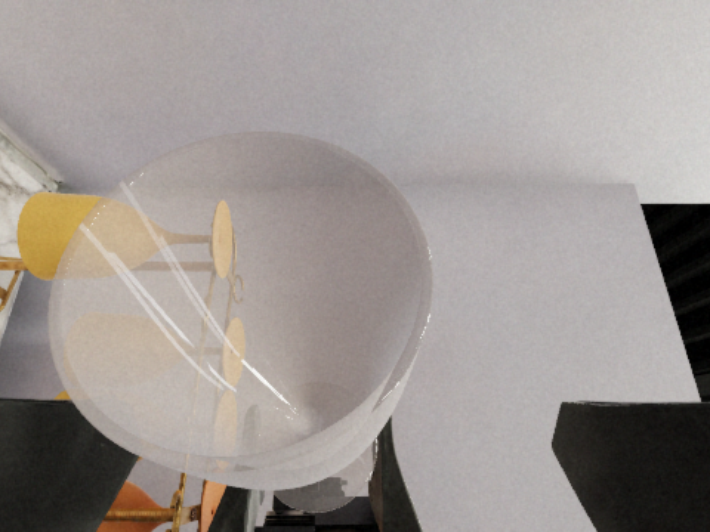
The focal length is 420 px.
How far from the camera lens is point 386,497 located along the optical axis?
231 millimetres

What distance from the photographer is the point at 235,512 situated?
0.224 meters

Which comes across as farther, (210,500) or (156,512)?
(210,500)

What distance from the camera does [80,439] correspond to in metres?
0.063

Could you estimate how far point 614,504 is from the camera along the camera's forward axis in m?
0.065

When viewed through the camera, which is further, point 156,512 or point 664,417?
point 156,512

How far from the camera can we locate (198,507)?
36.5cm

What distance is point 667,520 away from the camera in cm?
5.5

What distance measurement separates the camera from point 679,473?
0.054m

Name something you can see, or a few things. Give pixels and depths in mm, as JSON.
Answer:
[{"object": "clear wine glass", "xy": [259, 365], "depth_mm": 142}]

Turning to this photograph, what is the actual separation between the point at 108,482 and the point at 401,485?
0.195 m

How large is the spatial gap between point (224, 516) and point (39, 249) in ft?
0.941

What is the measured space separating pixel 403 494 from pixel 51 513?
20.9 centimetres

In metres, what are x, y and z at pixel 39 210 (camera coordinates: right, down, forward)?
(-0.278, -0.049, 0.360)

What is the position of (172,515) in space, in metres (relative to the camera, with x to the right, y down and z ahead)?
(-0.150, 0.203, 0.338)

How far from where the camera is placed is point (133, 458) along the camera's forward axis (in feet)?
0.262
